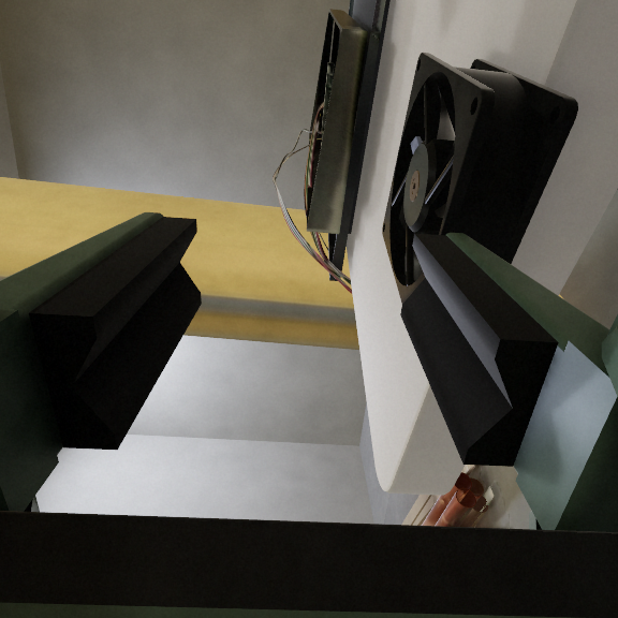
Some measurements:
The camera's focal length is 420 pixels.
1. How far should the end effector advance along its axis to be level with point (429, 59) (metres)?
Approx. 0.073 metres.
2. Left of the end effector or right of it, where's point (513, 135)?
Right.
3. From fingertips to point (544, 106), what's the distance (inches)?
Approx. 3.1 inches.
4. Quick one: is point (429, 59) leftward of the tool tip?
No.
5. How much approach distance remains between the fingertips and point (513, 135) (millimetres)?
Approx. 28 millimetres.
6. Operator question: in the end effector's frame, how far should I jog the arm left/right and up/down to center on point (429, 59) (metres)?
Right by 0.044 metres, up by 0.051 metres.
